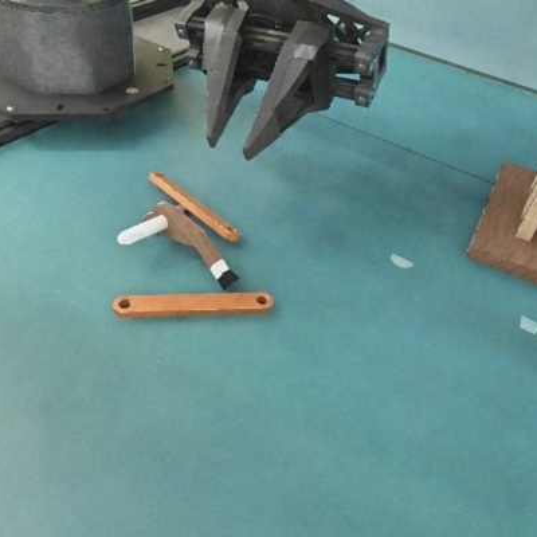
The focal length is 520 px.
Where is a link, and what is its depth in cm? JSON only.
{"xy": [199, 308], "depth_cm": 34.0}
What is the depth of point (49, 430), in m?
0.279
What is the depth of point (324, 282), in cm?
37.4
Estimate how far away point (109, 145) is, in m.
0.483
